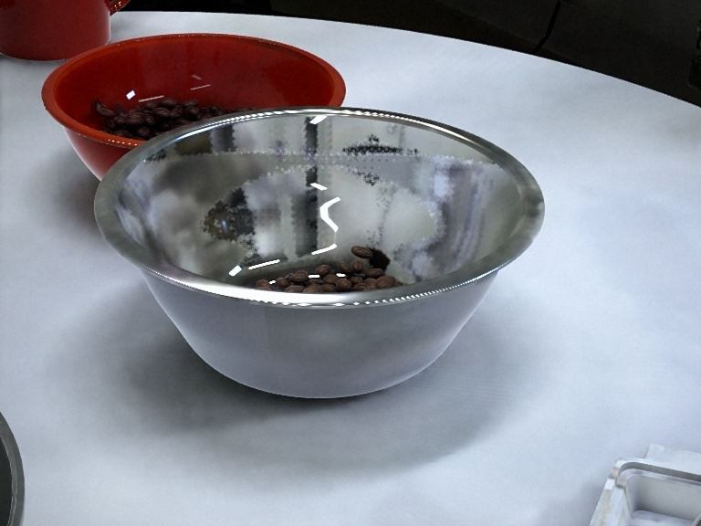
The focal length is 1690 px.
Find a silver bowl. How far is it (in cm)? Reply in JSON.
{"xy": [239, 215], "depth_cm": 83.4}
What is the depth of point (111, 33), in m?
1.140
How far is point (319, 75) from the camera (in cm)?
94.7
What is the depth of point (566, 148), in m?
0.987
